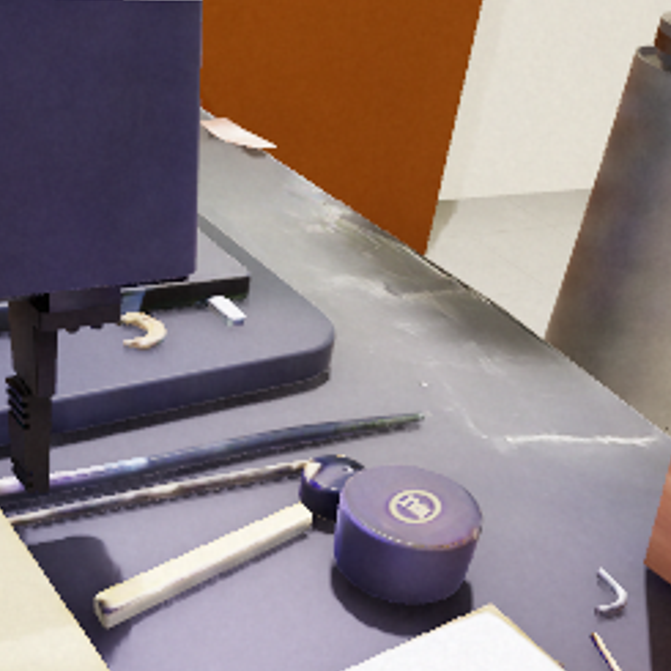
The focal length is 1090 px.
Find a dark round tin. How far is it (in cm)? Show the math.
Pixel: (420, 529)
Opposite edges: (336, 522), (476, 546)
Apparent size = √((476 − 336)² + (546 − 522)²) = 142 px
Real size ≈ 5.1 cm
Depth = focal length × real size ÷ apparent size = 1090 × 5.1 ÷ 142 = 39.1 cm
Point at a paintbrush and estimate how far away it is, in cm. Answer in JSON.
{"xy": [253, 442], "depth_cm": 44.9}
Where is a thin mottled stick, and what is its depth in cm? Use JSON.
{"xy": [214, 480], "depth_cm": 42.5}
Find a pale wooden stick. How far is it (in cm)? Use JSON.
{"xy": [212, 565], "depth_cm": 38.2}
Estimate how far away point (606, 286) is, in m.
1.07
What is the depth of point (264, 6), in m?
1.93
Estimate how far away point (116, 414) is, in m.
0.45
